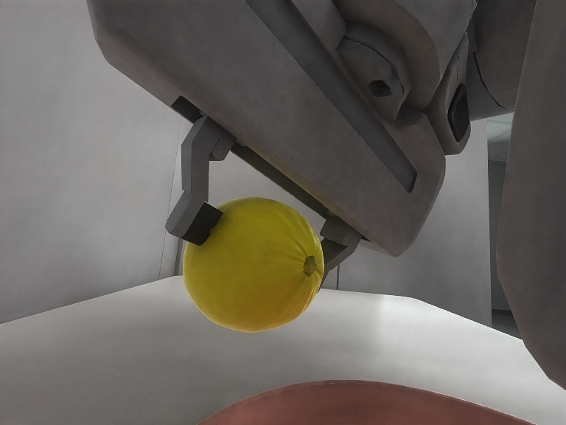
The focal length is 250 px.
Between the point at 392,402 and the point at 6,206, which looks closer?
the point at 392,402

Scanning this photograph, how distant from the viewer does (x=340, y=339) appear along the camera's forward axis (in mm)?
269

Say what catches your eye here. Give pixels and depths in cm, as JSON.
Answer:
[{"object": "yellow lemon", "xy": [239, 263], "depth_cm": 9.3}]

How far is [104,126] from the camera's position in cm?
34.5

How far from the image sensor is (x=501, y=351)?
280 millimetres

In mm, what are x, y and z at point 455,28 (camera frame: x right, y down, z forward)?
(78, -84, 113)

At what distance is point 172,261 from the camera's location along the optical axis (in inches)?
24.40

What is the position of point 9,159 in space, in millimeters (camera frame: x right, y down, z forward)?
(-251, -48, 227)

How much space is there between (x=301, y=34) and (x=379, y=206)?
0.317ft

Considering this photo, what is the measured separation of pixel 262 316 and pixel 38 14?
358 mm

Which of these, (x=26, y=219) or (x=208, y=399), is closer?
(x=208, y=399)

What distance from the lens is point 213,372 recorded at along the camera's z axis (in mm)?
177

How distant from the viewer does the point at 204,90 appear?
0.085 m

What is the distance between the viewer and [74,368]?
0.167 m

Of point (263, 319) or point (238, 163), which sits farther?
point (238, 163)

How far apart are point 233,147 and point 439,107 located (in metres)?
0.113

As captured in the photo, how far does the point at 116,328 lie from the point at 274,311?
229 millimetres

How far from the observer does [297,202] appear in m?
0.645
